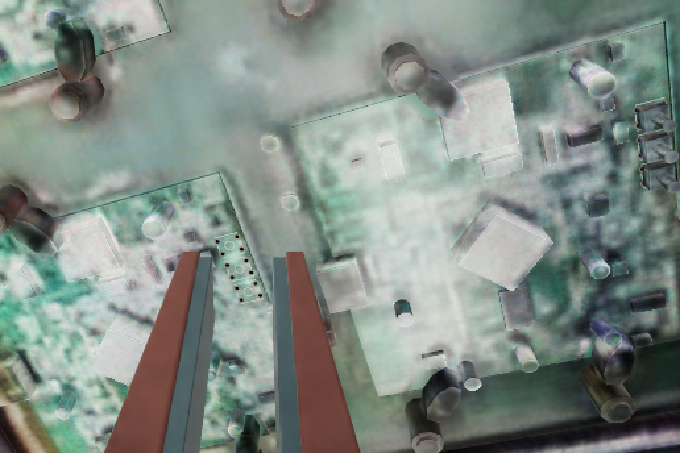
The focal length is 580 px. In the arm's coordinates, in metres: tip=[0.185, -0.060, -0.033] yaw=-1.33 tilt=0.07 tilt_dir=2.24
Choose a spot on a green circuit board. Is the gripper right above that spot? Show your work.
Green circuit board: at (442, 285)
Spot straight below the gripper: (253, 222)
Error right in the picture: about 0.057 m
Error up in the picture: about -0.019 m
Picture right, in the arm's axes = (cos(yaw), sin(yaw)) = (cos(-1.33), sin(-1.33)) = (0.238, -0.971)
Picture up, in the arm's axes = (-sin(yaw), cos(yaw)) = (0.971, 0.238)
Move = error right * picture right + error up * picture up = 0.057 * (0.238, -0.971) + (-0.019) * (0.971, 0.238) = (-0.005, -0.060) m
New position = tip + move = (0.185, -0.060) + (-0.005, -0.060) = (0.180, -0.120) m
Distance to move = sqrt((-0.005)^2 + (-0.060)^2) = 0.060 m
Lined up (within 0.02 m)? 0.060 >= 0.02, so no
